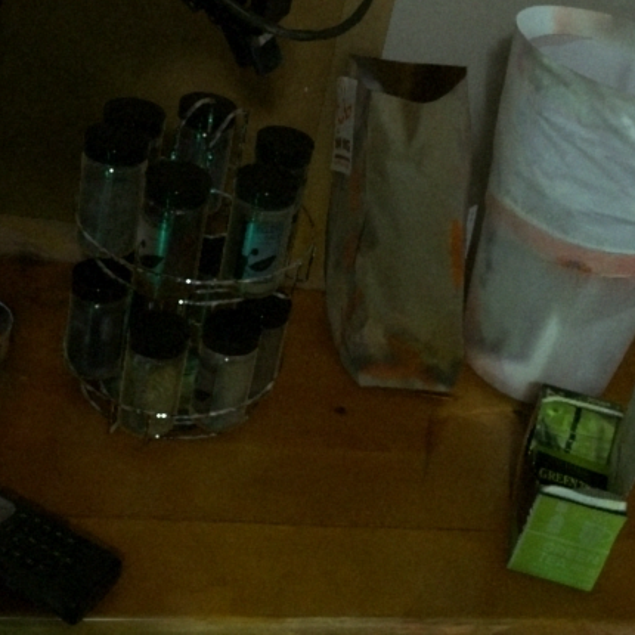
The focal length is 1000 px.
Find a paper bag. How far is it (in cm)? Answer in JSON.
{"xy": [423, 151], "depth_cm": 80.1}
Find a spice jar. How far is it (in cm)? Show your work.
Pixel: (161, 337)
Edge pixels: (146, 411), (163, 310)
Size in pixels = √((163 - 146)² + (411 - 310)²) = 102 px
Real size ≈ 7.6 cm
Depth = focal length · real size / size in pixels = 1000 · 7.6 / 102 = 74.5 cm
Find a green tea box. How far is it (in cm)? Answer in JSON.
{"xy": [550, 479], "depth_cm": 79.4}
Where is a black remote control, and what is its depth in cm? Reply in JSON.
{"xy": [49, 563], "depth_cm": 63.4}
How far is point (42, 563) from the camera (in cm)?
63.2
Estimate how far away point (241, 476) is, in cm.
77.5
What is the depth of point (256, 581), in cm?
69.6
